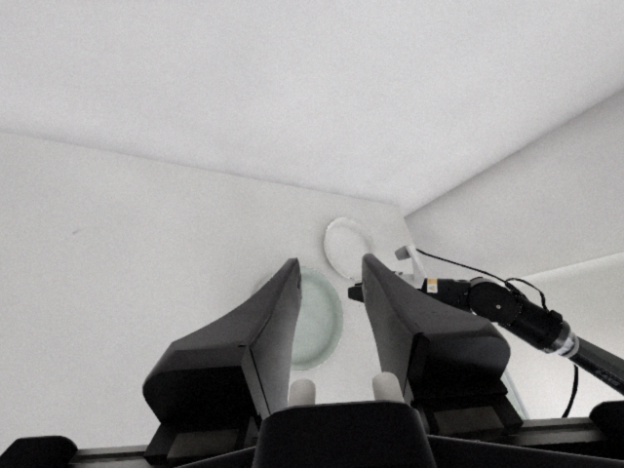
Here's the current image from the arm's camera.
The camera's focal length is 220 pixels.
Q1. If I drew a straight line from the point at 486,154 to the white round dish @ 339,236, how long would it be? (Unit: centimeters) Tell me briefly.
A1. Straight line: 53.8 cm.

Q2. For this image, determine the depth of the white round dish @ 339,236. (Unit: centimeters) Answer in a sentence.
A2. The white round dish @ 339,236 sits about 61.1 cm away.

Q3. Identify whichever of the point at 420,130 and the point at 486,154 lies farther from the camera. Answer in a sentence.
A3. The point at 486,154 is farther.

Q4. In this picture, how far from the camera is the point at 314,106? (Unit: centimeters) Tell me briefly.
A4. Estimated at 39.7 cm.

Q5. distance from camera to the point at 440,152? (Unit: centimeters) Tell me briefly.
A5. About 58.7 cm from the camera.

